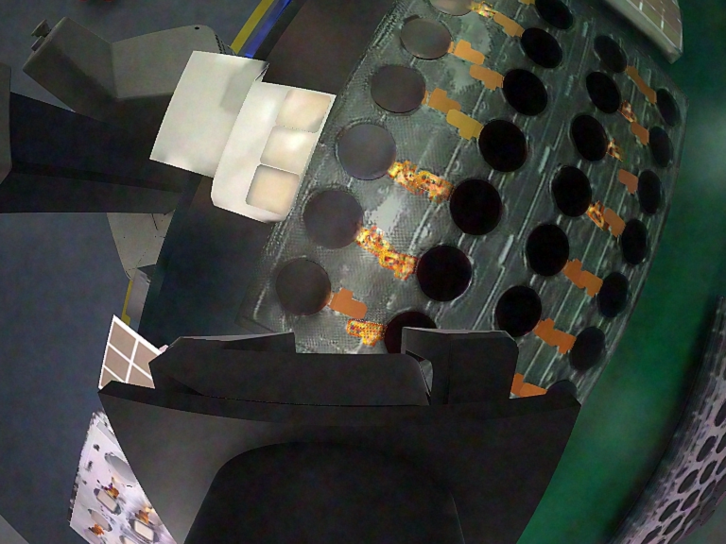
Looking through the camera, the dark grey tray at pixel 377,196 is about 22.9 cm away.
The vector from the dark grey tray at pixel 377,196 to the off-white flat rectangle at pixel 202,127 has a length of 13.9 cm.
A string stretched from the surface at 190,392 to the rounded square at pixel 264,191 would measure 15.6 cm.
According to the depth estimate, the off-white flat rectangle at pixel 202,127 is 20.5 cm from the camera.
